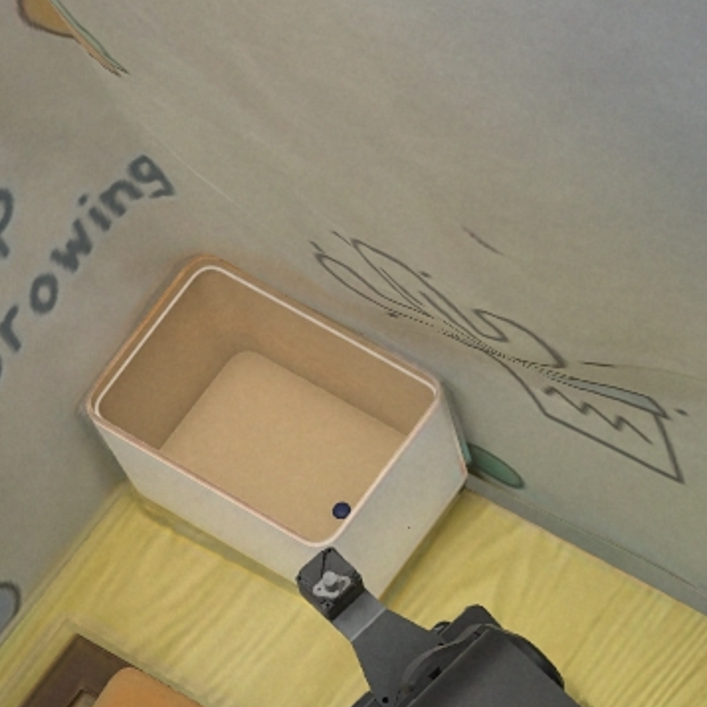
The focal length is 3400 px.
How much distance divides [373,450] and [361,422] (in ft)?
0.068

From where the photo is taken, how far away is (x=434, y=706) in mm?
1642

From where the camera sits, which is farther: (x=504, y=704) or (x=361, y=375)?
(x=361, y=375)

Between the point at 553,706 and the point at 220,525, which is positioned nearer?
the point at 553,706

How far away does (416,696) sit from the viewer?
66.56 inches

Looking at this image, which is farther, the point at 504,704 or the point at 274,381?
the point at 274,381

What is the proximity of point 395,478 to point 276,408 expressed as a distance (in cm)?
15.4

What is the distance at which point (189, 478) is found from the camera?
6.110 feet

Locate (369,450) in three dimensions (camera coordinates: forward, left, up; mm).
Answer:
(1945, -9, -55)

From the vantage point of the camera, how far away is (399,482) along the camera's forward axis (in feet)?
6.057

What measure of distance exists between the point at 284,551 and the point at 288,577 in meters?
0.044

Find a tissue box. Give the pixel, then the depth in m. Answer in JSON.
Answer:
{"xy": [240, 468], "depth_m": 1.959}

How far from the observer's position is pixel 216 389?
199.1 centimetres

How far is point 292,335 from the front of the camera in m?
1.943

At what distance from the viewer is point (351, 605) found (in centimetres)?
174.3

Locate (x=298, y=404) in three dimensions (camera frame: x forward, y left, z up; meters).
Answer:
(1.973, 0.032, -0.030)

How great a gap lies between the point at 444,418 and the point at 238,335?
180 millimetres

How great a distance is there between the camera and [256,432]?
77.52 inches
